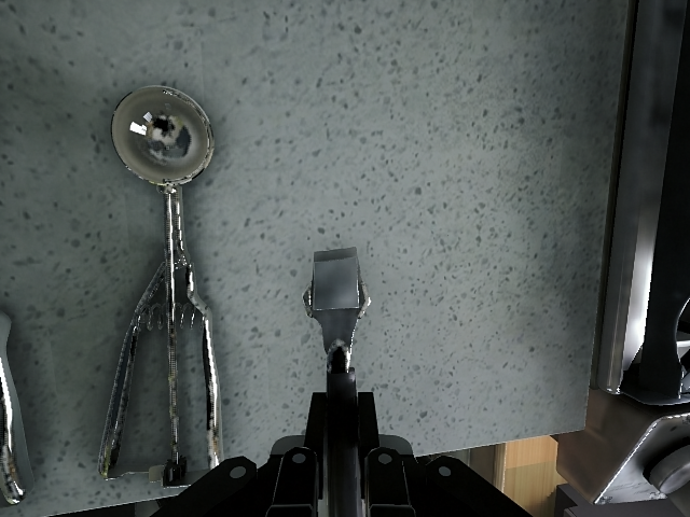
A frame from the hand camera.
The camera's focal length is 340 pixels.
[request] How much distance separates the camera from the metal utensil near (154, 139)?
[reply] around 168 mm
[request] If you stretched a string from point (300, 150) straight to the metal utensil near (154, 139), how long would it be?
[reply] around 72 mm
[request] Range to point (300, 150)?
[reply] around 189 mm
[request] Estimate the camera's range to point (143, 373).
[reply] around 189 mm
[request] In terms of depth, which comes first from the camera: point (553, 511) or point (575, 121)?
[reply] point (575, 121)
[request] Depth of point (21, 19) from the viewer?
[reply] around 157 mm
